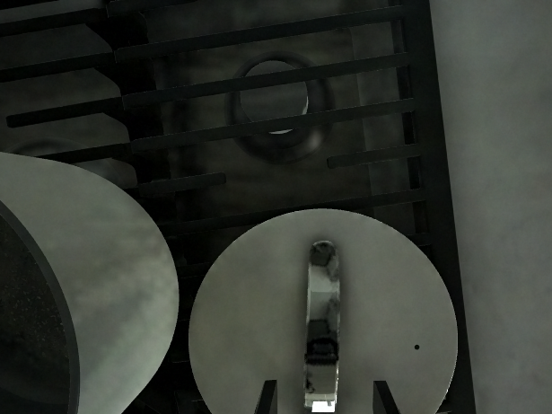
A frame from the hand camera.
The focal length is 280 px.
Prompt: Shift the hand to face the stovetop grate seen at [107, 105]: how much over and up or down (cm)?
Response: I'd say 16.8 centimeters to the left and 18.5 centimeters up.

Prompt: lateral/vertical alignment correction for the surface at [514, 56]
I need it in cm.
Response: Shift 17.7 centimeters to the right and 24.4 centimeters up.

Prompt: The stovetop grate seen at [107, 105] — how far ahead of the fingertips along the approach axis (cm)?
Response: The stovetop grate seen at [107, 105] is 6.7 centimeters ahead.

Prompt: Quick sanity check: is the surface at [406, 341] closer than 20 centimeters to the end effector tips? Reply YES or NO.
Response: YES.

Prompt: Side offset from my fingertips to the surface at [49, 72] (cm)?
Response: 21.3 centimeters to the left, more or less.

